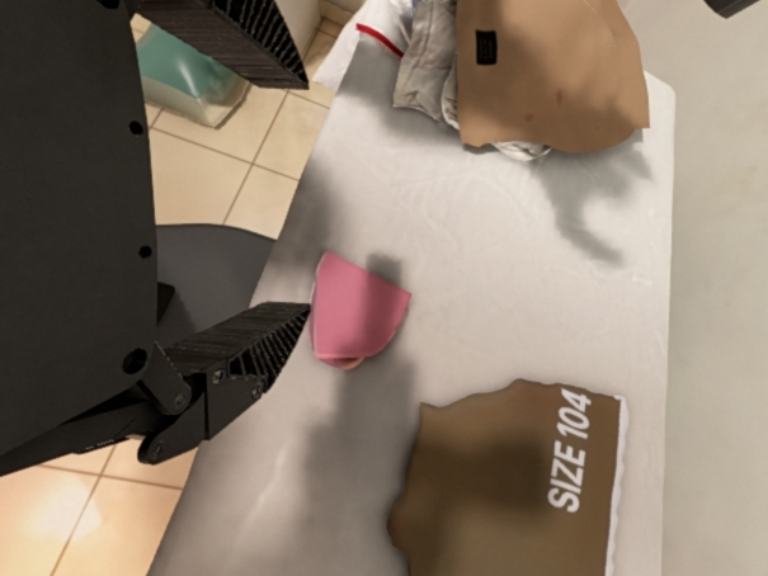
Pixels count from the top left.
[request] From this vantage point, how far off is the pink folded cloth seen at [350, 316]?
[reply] approximately 11.5 in
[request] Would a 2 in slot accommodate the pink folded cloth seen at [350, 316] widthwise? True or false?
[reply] false
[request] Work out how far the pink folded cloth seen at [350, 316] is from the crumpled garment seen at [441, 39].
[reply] approximately 11.8 in
